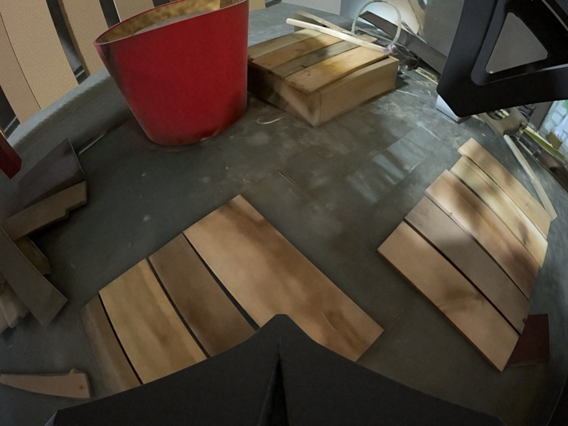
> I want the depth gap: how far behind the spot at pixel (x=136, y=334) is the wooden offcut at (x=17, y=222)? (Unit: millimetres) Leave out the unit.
51
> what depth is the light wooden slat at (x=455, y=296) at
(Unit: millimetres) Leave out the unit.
220
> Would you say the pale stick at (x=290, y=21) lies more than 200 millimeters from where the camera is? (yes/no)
yes
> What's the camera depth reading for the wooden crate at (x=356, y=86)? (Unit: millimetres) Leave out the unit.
363
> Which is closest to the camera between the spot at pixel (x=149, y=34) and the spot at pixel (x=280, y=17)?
spot at pixel (x=149, y=34)
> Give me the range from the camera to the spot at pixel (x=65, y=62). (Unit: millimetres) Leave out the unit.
490
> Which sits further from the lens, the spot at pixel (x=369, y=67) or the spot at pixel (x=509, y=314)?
spot at pixel (x=369, y=67)
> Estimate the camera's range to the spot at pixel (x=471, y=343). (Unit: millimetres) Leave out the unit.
192
